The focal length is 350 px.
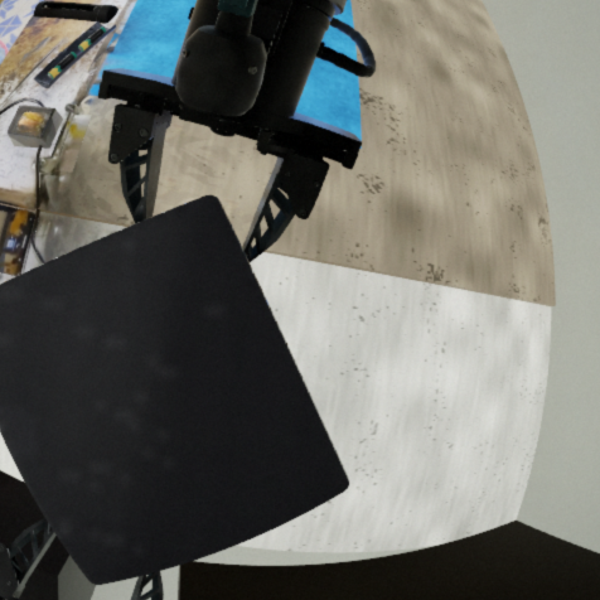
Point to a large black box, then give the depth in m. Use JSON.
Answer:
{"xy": [114, 416], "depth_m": 0.153}

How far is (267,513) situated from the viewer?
17.1cm

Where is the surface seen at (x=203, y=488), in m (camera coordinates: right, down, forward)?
(-0.045, 0.101, 0.162)

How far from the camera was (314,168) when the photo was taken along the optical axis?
0.546 ft

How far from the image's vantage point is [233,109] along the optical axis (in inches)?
3.97

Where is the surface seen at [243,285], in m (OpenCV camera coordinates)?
(-0.029, -0.007, 0.179)

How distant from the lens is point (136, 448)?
154 millimetres

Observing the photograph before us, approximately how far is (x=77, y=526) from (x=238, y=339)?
0.468 ft

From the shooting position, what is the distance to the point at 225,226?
0.179 m

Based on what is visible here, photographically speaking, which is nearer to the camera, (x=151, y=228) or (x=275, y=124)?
(x=275, y=124)

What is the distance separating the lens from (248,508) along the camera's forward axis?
16.8cm

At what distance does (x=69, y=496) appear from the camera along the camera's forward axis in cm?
14.0

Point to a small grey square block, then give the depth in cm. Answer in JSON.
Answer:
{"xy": [25, 120], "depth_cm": 24.7}

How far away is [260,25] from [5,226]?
1.083 ft

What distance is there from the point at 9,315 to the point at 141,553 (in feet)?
0.497

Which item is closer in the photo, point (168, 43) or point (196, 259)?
point (196, 259)

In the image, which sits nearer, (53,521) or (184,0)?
(53,521)

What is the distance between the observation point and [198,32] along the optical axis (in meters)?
0.084

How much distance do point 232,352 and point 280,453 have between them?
6.1cm
